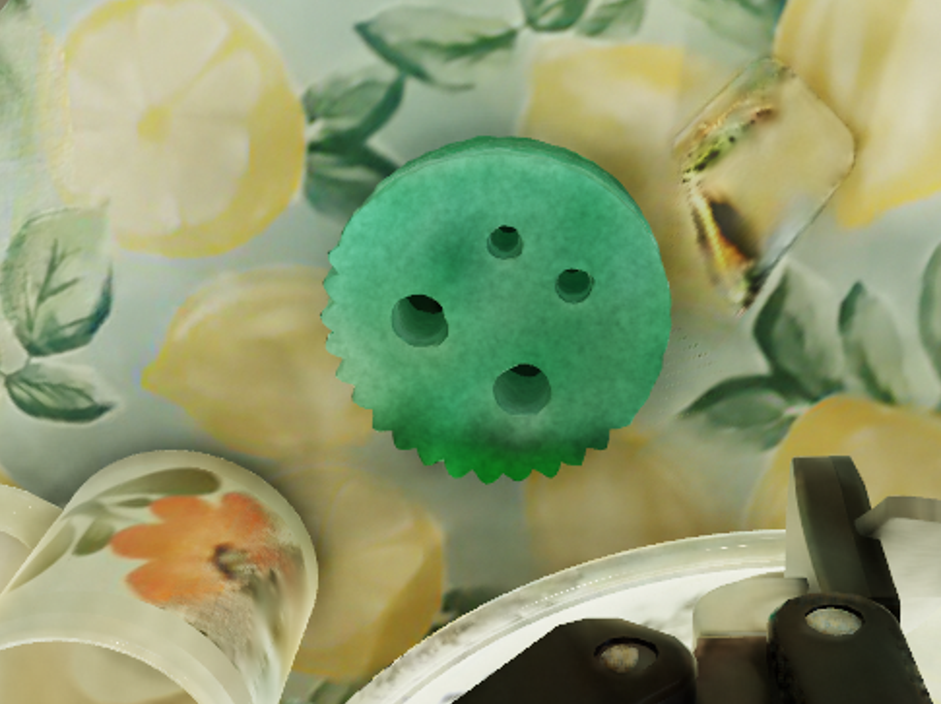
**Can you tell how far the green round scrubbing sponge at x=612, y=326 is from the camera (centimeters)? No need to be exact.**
About 38 cm.

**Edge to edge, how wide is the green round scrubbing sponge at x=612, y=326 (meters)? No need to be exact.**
About 0.09 m.

